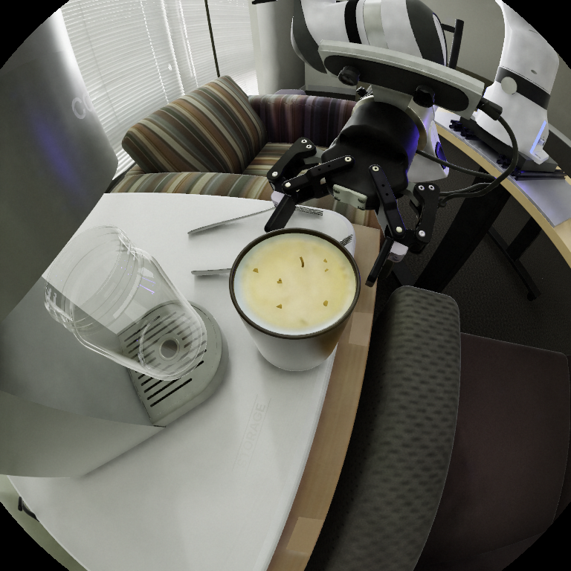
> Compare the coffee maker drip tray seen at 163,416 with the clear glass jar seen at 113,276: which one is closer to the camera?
The clear glass jar
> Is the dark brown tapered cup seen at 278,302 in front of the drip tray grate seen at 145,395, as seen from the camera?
Yes
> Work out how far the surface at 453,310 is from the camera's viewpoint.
316 mm
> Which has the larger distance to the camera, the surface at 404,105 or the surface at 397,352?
The surface at 397,352
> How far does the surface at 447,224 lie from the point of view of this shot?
1212 mm
